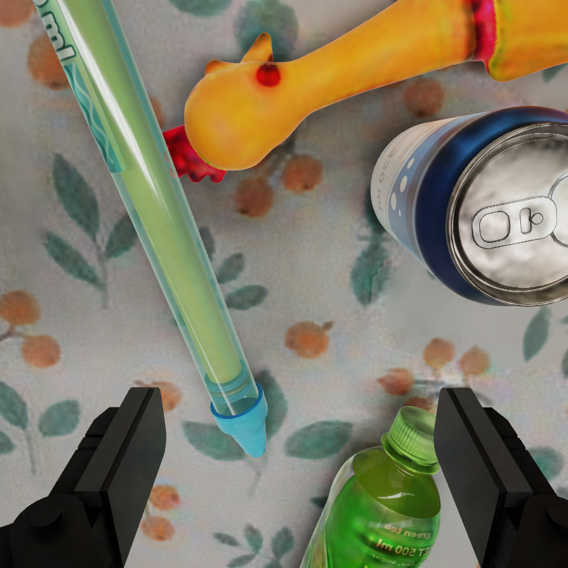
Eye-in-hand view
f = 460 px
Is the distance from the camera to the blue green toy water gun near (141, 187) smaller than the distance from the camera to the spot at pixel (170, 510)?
yes
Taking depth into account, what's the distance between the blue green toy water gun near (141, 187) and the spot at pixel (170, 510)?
roughly 9.3 inches
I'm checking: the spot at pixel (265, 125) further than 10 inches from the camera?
no
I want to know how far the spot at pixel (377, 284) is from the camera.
Its depth is about 10.6 inches.
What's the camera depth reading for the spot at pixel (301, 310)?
Maybe 10.9 inches.
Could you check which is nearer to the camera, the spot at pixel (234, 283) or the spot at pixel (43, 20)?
Going with the spot at pixel (43, 20).
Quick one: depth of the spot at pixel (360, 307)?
Estimated at 10.8 inches.
